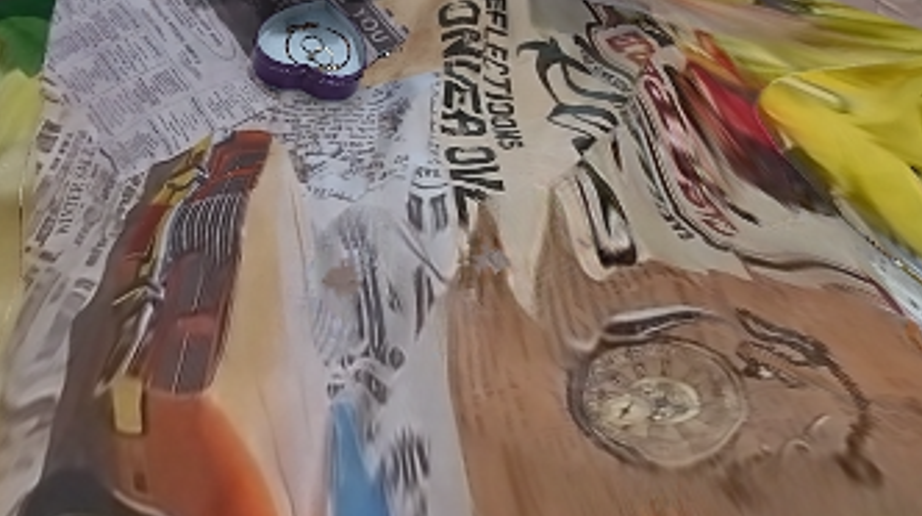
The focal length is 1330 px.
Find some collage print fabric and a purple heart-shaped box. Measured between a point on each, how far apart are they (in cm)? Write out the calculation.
Collage print fabric: pixel (856, 156), depth ~ 134.1 cm
Purple heart-shaped box: pixel (315, 84), depth ~ 123.4 cm
Difference across the image ~ 55.1 cm
Depth difference = 134.1 - 123.4 = 10.7 cm
Straight-line distance = sqrt(difference across the image**2 + depth difference**2) = sqrt(55.1**2 + 10.7**2) = 56.1 cm
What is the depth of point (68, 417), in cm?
103.7
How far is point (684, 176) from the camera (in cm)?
125.2
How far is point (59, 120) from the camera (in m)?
1.199
